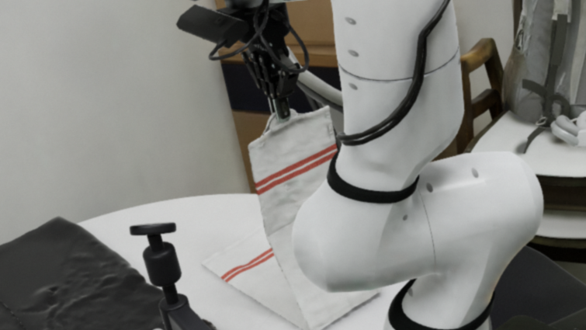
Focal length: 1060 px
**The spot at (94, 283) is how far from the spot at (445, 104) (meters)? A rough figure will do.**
about 1.1 meters

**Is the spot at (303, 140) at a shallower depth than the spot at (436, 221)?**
nope

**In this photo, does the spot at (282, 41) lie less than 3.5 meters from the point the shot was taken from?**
yep

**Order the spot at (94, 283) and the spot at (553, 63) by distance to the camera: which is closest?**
the spot at (94, 283)

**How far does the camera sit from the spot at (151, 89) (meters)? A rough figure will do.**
about 2.7 meters

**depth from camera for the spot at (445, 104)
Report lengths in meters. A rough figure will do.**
about 0.9 meters

